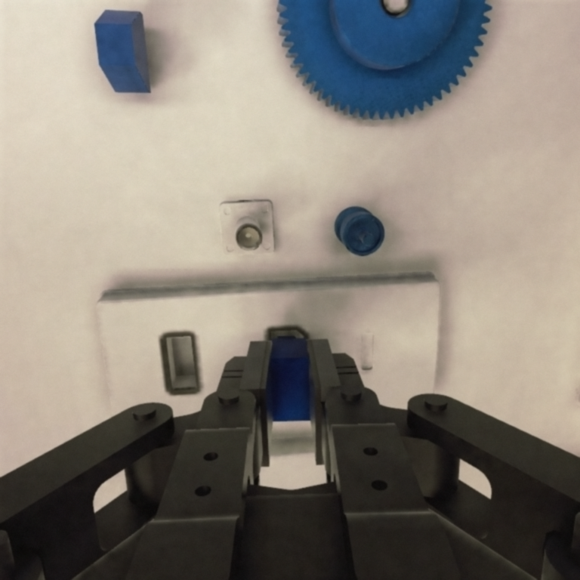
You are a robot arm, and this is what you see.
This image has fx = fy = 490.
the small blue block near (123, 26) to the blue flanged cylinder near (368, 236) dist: 0.09 metres
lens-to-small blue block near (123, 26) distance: 0.12 metres
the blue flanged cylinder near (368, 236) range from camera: 0.15 metres
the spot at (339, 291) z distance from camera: 0.17 metres
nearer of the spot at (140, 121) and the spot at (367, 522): the spot at (367, 522)
